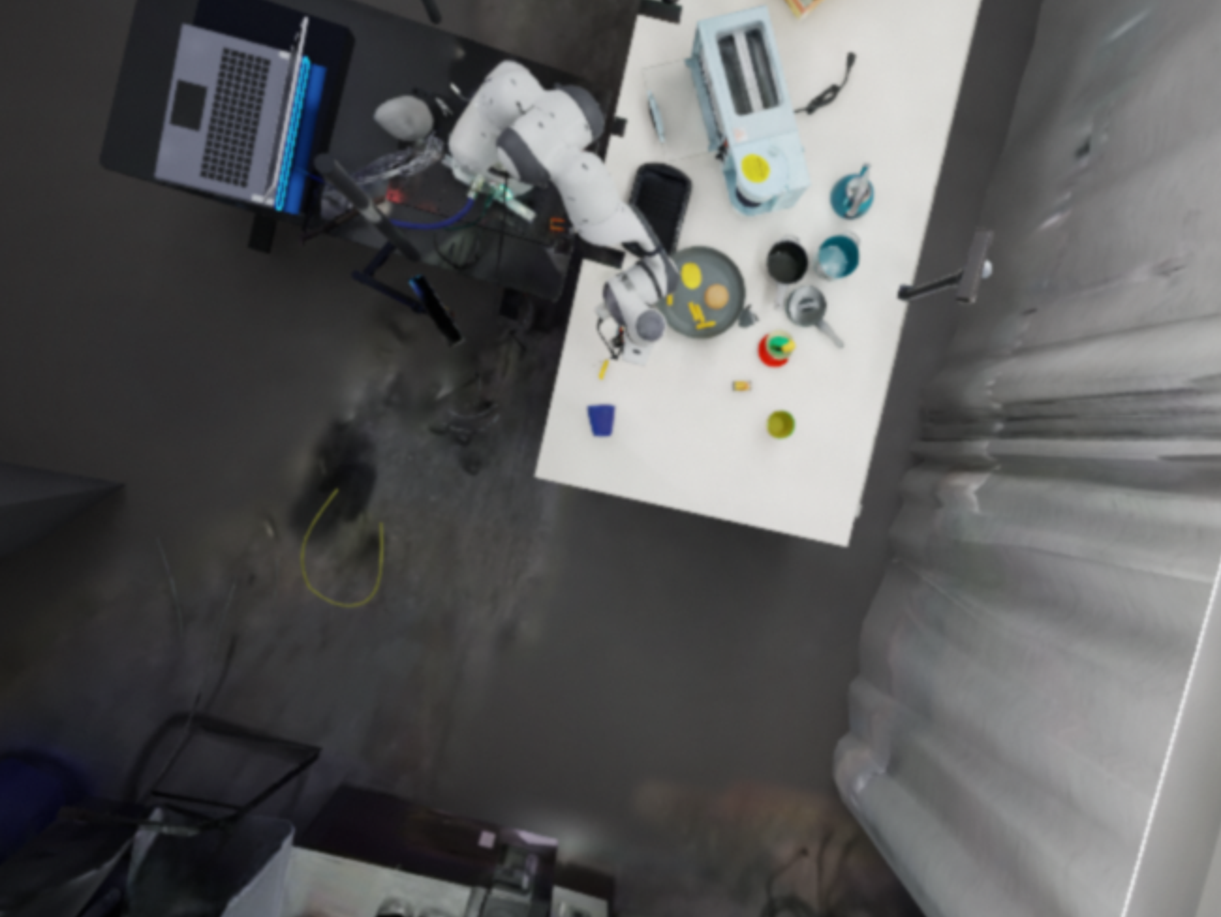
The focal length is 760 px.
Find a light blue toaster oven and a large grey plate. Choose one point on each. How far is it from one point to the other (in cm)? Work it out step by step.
Light blue toaster oven: pixel (761, 153), depth ≈ 190.9 cm
Large grey plate: pixel (710, 275), depth ≈ 211.7 cm
Offset across the image ≈ 27.4 cm
Depth offset = 211.7 - 190.9 = 20.8 cm
Total distance = √(offset across the image² + depth offset²) = √(27.4² + 20.8²) = 34.4 cm
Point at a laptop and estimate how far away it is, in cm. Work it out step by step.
Location: (207, 145)
Opposite edges: (226, 196), (254, 43)
Span in pixels = √((254 - 226)² + (196 - 43)²) = 156 px
Real span ≈ 38.3 cm
Depth = focal length · real span / span in pixels = 760 · 38.3 / 156 = 186.6 cm
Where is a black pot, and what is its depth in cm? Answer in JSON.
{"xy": [780, 260], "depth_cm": 214.0}
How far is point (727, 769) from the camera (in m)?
3.009
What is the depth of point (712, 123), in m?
2.059
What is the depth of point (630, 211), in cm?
158.7
